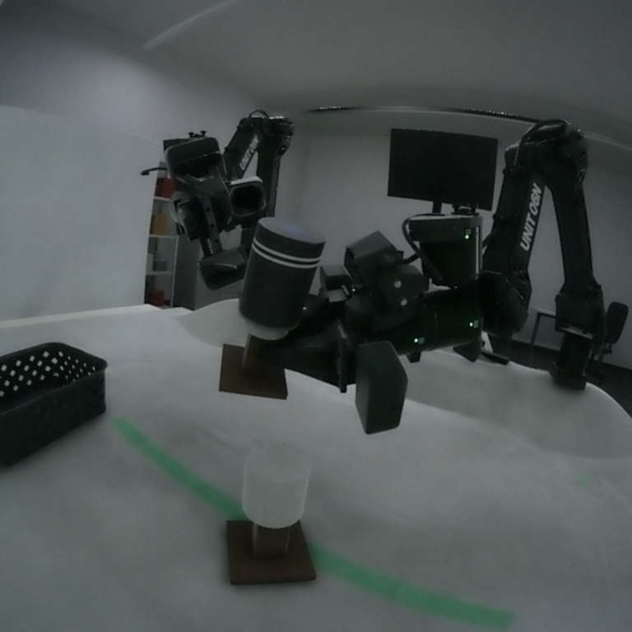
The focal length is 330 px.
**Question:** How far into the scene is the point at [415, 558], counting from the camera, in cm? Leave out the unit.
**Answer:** 20.6

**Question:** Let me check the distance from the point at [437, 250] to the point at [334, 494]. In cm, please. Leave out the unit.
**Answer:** 24.3

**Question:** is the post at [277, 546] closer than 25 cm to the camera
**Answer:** Yes

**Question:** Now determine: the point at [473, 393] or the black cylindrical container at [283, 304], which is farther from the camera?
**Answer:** point at [473, 393]

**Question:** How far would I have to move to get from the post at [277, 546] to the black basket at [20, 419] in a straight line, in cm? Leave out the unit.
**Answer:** 32.5

